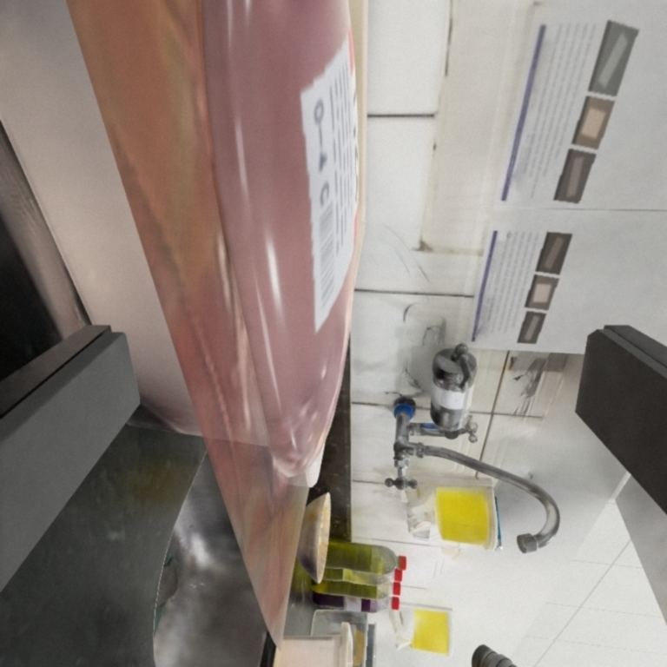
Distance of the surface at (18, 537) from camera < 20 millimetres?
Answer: No.
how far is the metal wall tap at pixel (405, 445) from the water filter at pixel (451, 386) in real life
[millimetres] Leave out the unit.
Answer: 133
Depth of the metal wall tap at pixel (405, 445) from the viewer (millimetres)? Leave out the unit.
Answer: 708
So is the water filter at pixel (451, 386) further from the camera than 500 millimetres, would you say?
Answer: Yes.
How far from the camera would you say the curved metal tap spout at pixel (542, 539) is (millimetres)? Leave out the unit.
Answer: 557
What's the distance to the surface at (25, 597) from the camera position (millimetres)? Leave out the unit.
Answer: 203
